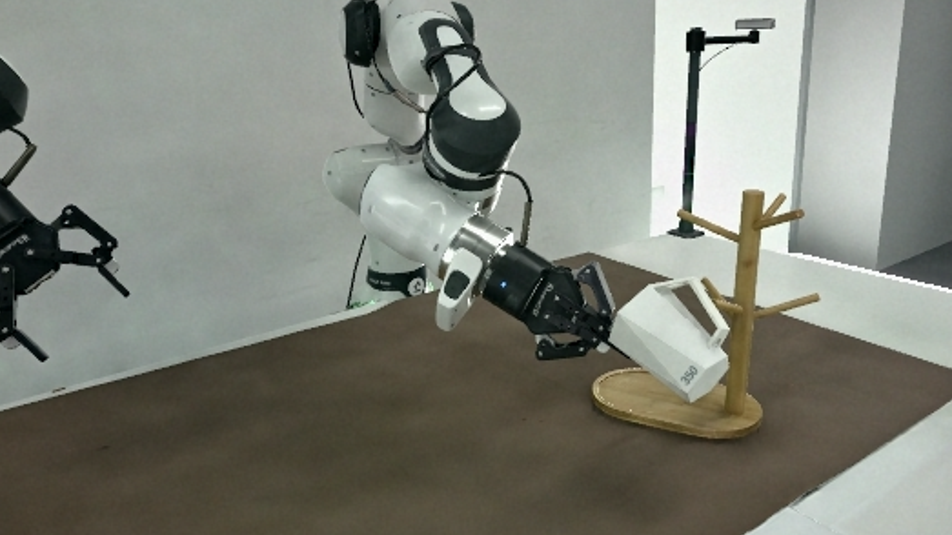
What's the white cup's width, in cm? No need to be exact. Maybe 12 cm.
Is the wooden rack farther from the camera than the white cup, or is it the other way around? The wooden rack, by depth.
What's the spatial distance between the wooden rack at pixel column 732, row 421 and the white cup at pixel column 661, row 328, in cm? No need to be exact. Estimated: 23 cm.
